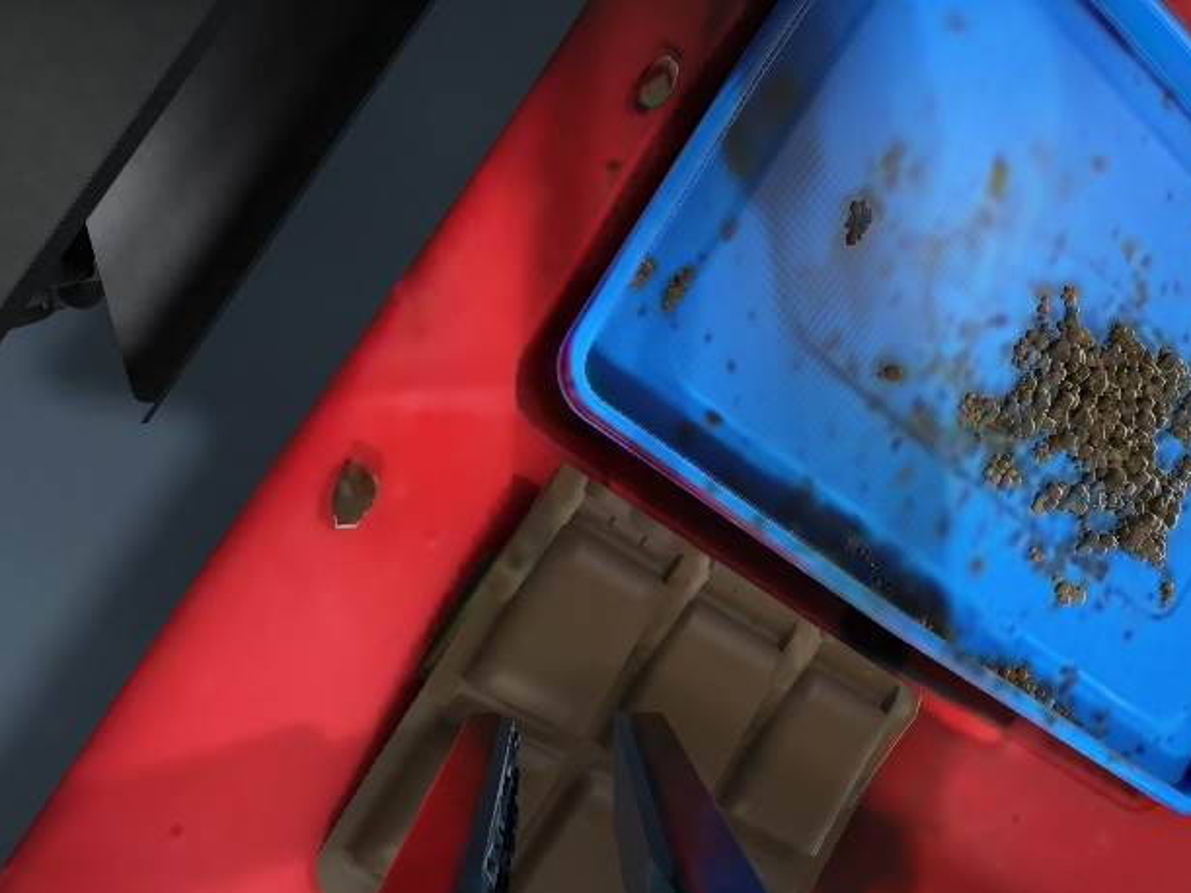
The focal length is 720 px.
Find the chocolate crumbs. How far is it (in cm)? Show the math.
Location: (1112, 429)
Edges: (1106, 485), (1138, 397)
Span in pixels = sqrt((1138 - 1106)^2 + (485 - 397)^2) = 94 px
Actual span ≈ 2.5 cm
Distance = focal length * actual span / span in pixels = 720 * 2.5 / 94 = 19.1 cm
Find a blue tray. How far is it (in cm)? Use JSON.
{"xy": [864, 137], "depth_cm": 16.7}
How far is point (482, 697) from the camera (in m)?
0.152
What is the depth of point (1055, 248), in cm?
18.2
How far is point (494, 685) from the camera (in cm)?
14.8
